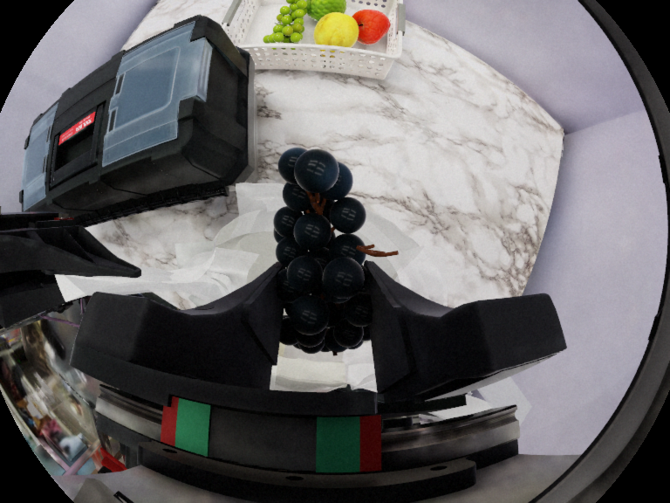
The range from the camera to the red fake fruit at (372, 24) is 0.281 m.
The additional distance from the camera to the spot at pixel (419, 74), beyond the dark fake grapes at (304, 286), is 0.245 m.
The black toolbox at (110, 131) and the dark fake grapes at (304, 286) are 0.260 m apart.
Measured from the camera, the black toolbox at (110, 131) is 0.159 m away.
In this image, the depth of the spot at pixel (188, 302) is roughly 0.389 m.
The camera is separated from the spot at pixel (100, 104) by 0.158 m.
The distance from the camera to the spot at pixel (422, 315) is 0.061 m.
